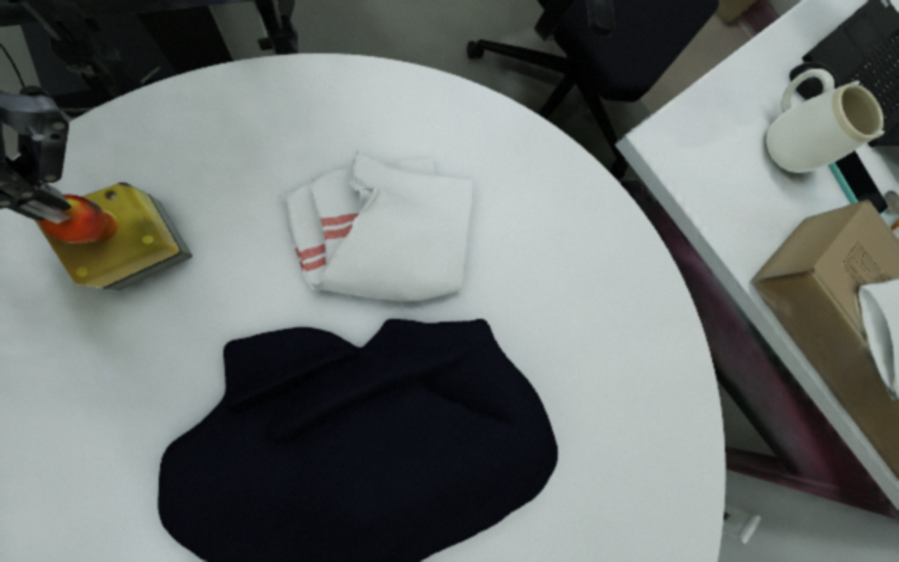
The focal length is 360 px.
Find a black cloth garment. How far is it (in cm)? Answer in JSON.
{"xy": [429, 441], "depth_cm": 32.3}
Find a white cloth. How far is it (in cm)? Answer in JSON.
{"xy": [424, 215], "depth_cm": 40.1}
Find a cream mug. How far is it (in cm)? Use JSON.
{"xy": [843, 132], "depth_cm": 52.2}
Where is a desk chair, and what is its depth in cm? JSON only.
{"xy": [607, 47], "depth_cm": 93.1}
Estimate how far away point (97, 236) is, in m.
0.300
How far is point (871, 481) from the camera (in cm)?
58.9
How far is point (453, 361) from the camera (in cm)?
36.5
